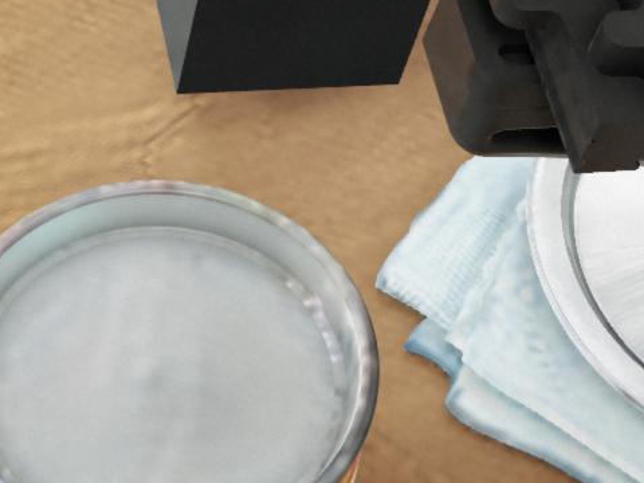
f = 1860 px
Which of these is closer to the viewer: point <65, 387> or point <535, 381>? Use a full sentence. Between point <65, 387> and point <535, 381>, the one that comes first in depth is point <65, 387>.
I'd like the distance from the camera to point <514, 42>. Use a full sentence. Point <514, 42> has a depth from the camera of 245mm.
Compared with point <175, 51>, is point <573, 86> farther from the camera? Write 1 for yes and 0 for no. 1
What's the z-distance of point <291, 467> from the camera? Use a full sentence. The camera is separated from point <291, 467> by 276mm.
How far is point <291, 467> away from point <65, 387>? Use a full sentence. The direct distance between point <291, 467> and point <65, 387> works out to 37mm.
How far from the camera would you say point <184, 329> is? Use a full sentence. From the viewpoint of this photo, point <184, 329> is 289mm away.
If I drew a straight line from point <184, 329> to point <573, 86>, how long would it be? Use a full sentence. Measured point to point, point <184, 329> and point <573, 86> are 84mm apart.
